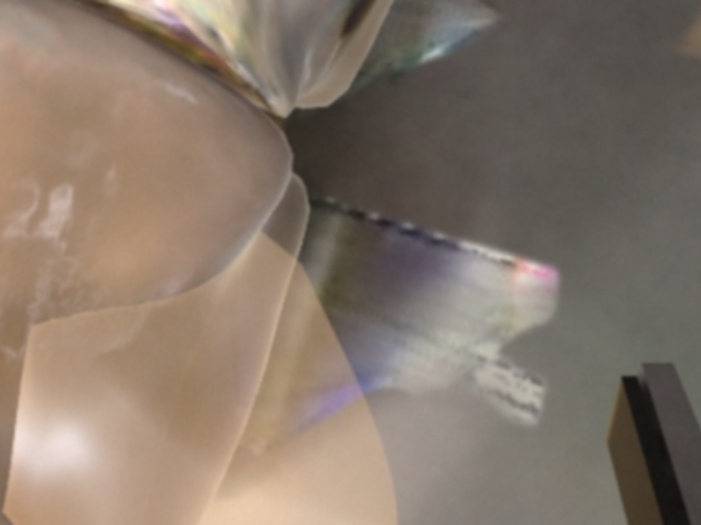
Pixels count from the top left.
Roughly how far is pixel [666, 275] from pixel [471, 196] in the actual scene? They're about 79mm apart.
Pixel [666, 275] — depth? 387mm or so.
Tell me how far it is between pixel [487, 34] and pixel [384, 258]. 98mm or so.
